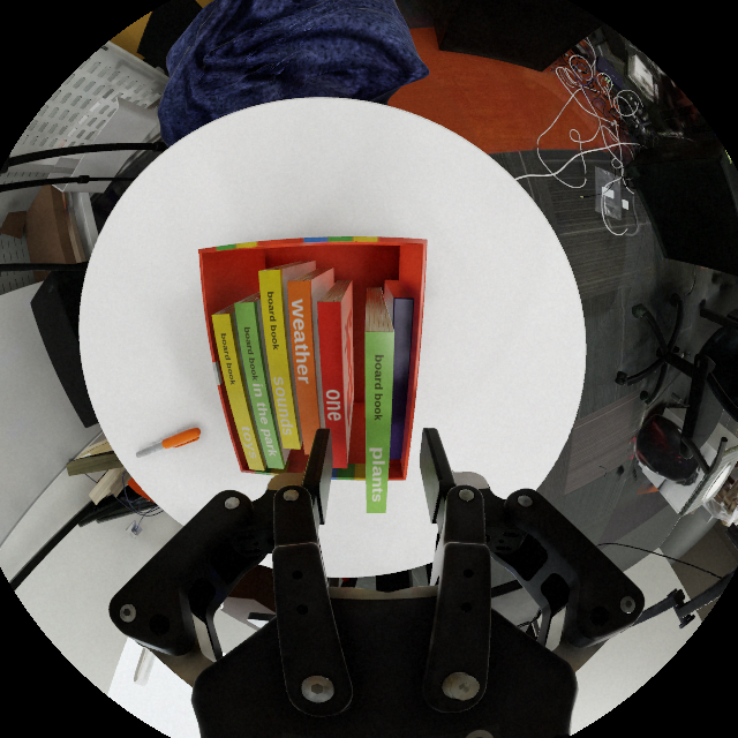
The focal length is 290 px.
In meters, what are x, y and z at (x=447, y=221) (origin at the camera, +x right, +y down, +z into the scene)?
(0.059, -0.109, 0.190)

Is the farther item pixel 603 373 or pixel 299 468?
pixel 603 373

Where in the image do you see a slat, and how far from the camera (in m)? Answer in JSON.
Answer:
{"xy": [73, 469], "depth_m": 0.510}

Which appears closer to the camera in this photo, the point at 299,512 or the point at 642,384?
the point at 299,512

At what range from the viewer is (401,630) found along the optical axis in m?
0.043

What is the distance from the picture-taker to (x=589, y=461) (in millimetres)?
1285

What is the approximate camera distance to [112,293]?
20.3cm

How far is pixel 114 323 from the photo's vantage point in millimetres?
216

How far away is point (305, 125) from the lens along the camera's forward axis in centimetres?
15.7

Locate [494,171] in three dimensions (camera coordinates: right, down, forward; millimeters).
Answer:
(96, -152, 171)

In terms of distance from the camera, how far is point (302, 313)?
4.95 inches

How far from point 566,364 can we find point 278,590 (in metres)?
0.289

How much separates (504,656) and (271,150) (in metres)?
0.279

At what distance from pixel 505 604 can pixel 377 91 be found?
82.0cm

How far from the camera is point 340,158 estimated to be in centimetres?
17.0

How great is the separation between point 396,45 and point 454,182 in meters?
0.204

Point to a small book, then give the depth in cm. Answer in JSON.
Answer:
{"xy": [378, 430], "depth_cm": 11.6}

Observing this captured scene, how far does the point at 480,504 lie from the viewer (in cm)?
7.6

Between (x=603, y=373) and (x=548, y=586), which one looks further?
(x=603, y=373)
